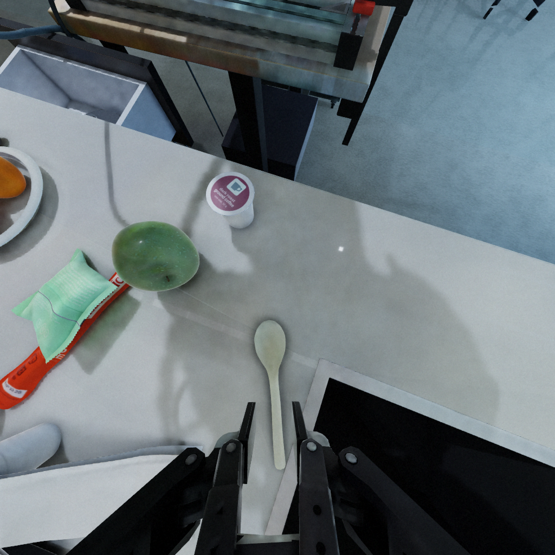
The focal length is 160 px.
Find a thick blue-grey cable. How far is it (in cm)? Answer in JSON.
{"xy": [32, 30], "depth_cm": 31.6}
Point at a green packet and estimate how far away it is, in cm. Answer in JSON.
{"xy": [84, 285], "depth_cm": 16.9}
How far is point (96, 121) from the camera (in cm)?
24.0
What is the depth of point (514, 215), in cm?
112.7
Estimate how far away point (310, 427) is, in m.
0.174
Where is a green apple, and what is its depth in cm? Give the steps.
Location: (156, 263)
Edges: (155, 221), (155, 291)
Apparent size = 291 - 221 = 70 px
Real size: about 6.9 cm
Depth = focal length * real size / apparent size = 160 * 6.9 / 70 = 15.8 cm
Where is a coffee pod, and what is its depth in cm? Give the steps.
Location: (240, 192)
Edges: (220, 214), (249, 180)
Apparent size = sqrt((249 - 220)^2 + (214 - 180)^2) = 45 px
Real size: about 4.8 cm
Depth = focal length * real size / apparent size = 160 * 4.8 / 45 = 17.1 cm
